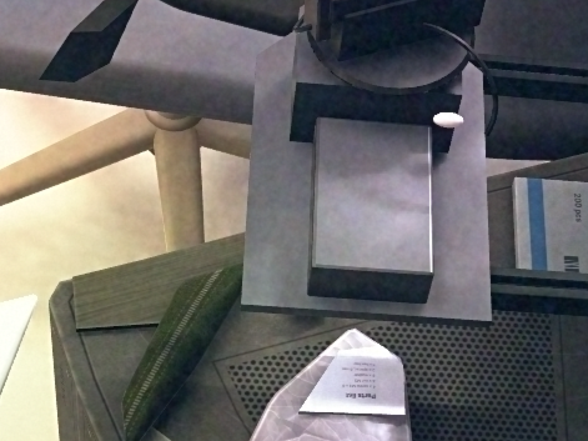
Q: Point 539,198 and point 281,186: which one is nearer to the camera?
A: point 281,186
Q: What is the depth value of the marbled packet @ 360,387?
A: 122.3 centimeters
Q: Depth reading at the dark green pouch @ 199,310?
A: 124.4 centimeters
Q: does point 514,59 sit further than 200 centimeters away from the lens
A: no
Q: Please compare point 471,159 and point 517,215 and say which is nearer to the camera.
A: point 471,159
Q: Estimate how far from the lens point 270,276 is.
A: 103.9 centimeters
